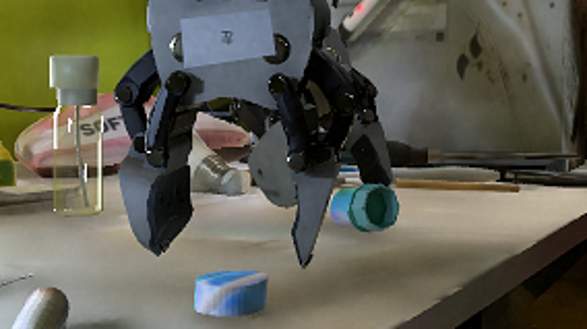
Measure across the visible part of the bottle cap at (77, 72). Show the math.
True span: about 3.0 cm
Endpoints: (50, 72), (99, 72)
Apparent span = 99 - 50 = 49 px
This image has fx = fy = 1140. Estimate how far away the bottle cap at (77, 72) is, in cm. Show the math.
Depth = focal length * true span / apparent span = 1140 * 3.0 / 49 = 69.8 cm
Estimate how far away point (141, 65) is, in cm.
49.2
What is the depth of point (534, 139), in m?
0.97
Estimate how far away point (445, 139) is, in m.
1.02
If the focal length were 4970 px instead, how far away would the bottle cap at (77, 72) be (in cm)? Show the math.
Depth = focal length * true span / apparent span = 4970 * 3.0 / 49 = 304.3 cm
